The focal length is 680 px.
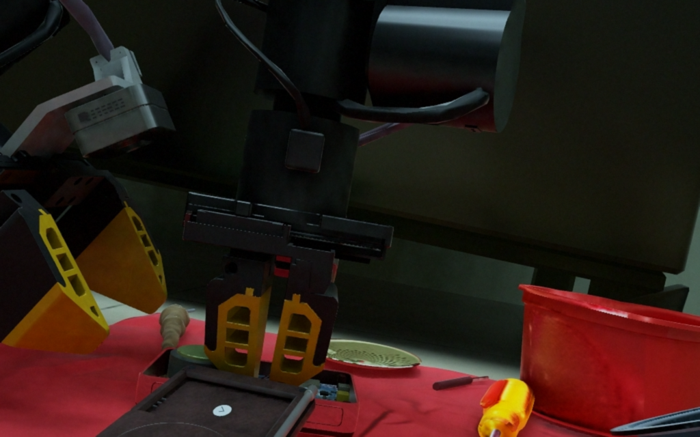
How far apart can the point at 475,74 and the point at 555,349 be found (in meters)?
0.21

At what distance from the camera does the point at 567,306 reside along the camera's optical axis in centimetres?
42.0

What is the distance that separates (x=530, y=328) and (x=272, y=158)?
226 millimetres

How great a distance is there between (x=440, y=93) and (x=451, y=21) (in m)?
0.03

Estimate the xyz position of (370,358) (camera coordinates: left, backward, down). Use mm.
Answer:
(-16, -532, 110)

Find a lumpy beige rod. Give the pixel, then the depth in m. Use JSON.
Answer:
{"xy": [173, 328], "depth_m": 0.487}

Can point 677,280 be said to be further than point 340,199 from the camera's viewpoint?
Yes

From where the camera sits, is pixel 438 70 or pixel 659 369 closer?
pixel 438 70

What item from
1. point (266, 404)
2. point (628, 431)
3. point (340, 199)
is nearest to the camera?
point (628, 431)

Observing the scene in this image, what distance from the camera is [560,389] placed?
1.398 feet

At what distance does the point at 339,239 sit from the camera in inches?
12.67

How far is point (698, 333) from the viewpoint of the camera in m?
0.43

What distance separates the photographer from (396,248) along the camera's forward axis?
1.29 meters

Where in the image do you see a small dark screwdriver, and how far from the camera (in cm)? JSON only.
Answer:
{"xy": [457, 381], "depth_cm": 48.6}

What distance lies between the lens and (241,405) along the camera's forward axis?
0.30 m

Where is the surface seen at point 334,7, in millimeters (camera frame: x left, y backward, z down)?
(7, -320, -99)

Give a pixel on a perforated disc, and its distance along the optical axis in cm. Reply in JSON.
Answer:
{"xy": [341, 351], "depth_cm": 53.6}

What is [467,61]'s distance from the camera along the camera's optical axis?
291 mm

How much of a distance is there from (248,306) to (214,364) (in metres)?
0.04

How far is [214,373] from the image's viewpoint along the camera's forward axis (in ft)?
1.06
